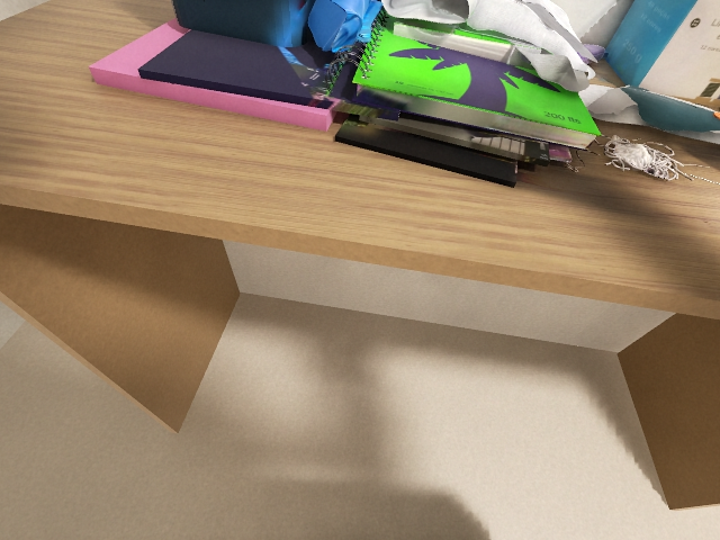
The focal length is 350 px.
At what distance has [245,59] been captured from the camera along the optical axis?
31.8cm

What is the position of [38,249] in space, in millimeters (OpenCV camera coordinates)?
(-365, -24, 424)

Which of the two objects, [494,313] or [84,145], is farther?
[494,313]

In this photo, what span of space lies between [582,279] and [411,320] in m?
0.858

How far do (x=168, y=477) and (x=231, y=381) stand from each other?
0.741ft

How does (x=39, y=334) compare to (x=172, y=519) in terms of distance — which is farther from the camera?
(x=39, y=334)

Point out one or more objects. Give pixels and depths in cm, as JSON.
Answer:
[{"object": "dark book", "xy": [439, 154], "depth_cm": 27.7}, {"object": "pink book", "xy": [132, 59], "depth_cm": 31.5}, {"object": "green spiral notebook", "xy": [442, 71], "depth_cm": 30.5}]

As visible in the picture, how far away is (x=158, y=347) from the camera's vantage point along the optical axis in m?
0.695

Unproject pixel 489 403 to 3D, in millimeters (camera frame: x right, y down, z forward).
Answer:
(345, 351, 917)

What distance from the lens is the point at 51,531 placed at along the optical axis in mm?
714

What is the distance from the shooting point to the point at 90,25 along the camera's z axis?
384 millimetres

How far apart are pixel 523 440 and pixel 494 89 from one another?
2.831 ft

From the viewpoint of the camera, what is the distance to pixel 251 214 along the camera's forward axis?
0.228 meters

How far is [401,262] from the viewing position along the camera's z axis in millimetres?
228

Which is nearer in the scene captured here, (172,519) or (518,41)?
(518,41)

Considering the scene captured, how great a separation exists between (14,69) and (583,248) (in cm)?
47.7

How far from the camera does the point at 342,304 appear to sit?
105.2cm

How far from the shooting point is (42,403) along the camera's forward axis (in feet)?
2.813
